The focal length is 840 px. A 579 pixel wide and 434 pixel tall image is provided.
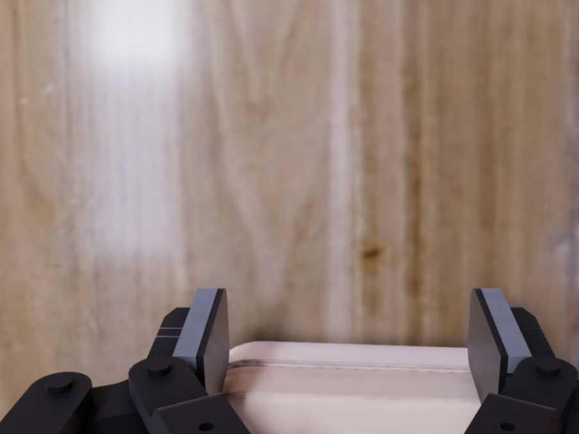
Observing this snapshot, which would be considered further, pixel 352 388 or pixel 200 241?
pixel 200 241

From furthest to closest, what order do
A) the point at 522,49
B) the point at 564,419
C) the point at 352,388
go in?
the point at 522,49, the point at 352,388, the point at 564,419

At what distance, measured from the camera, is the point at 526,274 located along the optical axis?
9.59 inches

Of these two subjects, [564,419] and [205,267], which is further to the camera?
[205,267]

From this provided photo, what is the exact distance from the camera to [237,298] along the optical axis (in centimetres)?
25.1

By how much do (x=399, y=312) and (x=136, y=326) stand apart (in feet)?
0.258

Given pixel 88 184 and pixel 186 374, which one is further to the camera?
pixel 88 184

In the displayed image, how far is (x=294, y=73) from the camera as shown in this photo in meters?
0.242

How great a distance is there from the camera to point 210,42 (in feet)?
0.797

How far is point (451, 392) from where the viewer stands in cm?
20.4

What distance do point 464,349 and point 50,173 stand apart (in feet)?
0.433

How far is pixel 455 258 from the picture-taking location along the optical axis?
0.245 meters

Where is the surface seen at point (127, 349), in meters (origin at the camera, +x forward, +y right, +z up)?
(0.255, -0.048, -0.040)

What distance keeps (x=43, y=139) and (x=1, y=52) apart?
0.027 m

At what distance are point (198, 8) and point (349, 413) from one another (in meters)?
0.122

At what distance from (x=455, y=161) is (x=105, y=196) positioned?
0.338 ft

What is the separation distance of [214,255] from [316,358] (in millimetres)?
44

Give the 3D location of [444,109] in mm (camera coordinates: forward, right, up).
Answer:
(240, 45, 31)

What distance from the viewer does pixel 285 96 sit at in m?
0.243

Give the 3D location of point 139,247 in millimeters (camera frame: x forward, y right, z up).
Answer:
(251, -44, -9)

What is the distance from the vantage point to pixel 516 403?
0.481ft

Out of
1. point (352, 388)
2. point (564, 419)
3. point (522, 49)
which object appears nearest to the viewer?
point (564, 419)

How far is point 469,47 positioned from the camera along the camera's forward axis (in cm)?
23.8
